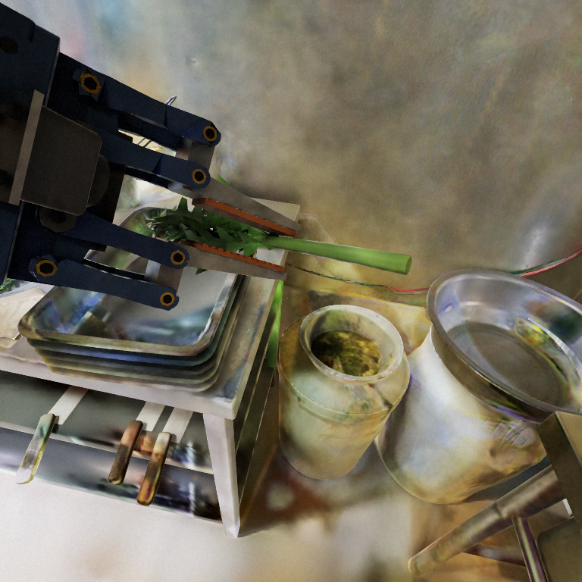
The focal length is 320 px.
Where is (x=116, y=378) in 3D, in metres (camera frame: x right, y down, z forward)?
(-0.213, 0.107, 0.395)

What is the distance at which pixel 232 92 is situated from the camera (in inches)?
31.18

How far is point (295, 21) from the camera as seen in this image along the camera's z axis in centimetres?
68.8

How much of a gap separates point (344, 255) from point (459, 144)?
0.799 metres

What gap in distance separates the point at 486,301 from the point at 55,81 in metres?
1.066

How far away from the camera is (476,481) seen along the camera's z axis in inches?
34.75

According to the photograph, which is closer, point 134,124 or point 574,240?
point 134,124

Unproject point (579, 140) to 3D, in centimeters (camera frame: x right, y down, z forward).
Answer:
(64.8, -33.8, 72.8)

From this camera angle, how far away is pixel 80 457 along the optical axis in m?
0.967

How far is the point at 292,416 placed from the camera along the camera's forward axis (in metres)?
0.917

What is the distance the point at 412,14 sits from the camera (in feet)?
2.124

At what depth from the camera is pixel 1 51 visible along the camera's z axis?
0.094 metres

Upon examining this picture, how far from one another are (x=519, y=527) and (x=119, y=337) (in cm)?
70.9

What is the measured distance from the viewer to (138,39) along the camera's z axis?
2.475 feet

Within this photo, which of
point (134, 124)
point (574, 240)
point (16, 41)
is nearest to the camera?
point (16, 41)

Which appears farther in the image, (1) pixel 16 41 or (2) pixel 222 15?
(2) pixel 222 15

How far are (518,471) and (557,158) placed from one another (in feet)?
2.541
